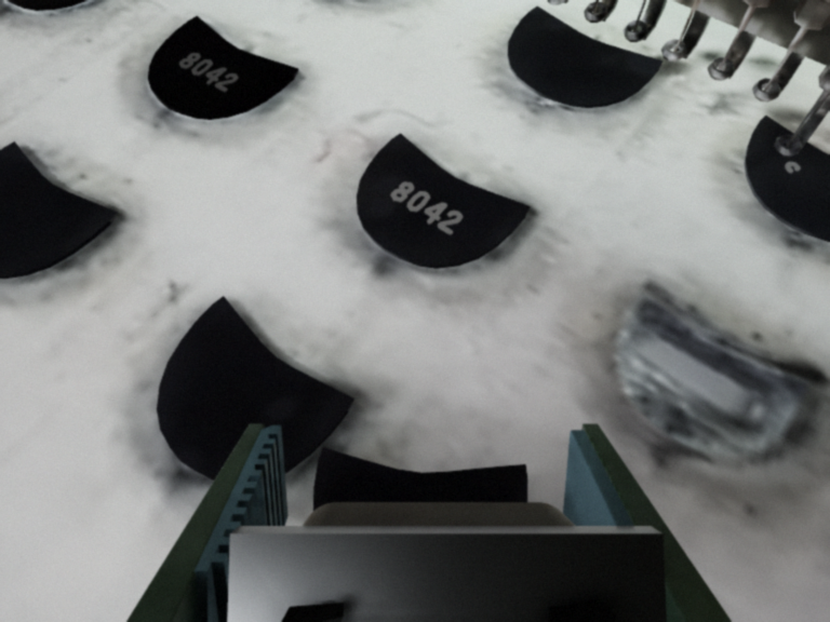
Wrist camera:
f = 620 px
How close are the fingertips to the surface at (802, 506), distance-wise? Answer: approx. 98 mm
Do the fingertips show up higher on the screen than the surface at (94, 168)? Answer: no
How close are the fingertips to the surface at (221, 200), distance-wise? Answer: approx. 116 mm
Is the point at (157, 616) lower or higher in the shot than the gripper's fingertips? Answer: lower
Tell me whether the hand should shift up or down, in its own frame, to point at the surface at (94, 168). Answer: up
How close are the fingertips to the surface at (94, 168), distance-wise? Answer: approx. 155 mm
